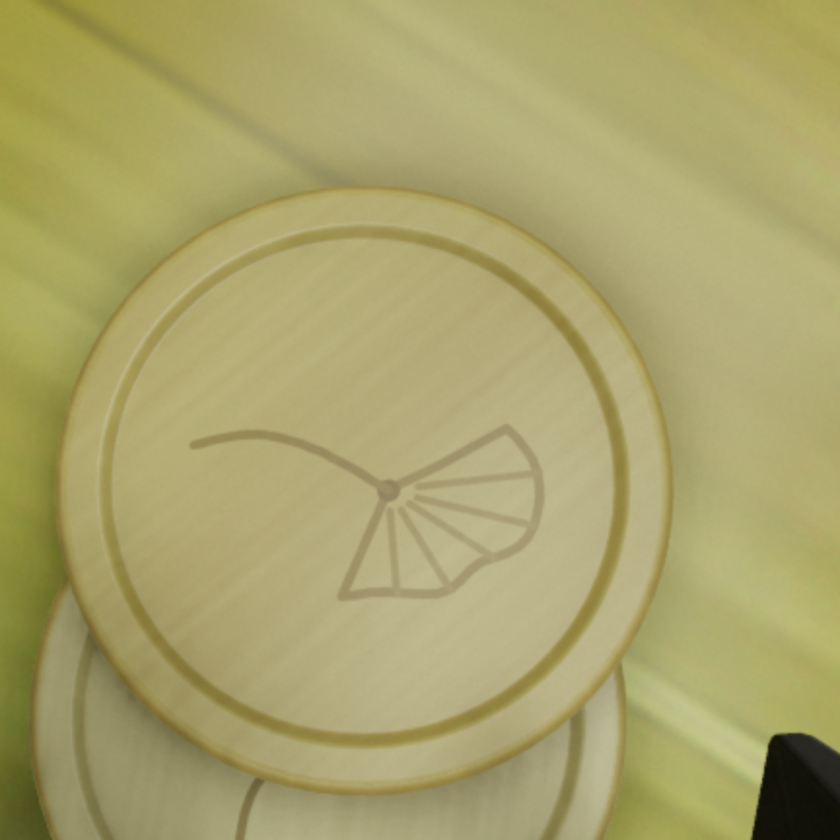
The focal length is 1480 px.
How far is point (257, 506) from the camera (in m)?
0.184
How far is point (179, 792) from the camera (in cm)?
19.0
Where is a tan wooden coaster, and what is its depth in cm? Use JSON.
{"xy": [329, 549], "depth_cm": 18.3}
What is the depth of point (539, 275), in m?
0.187
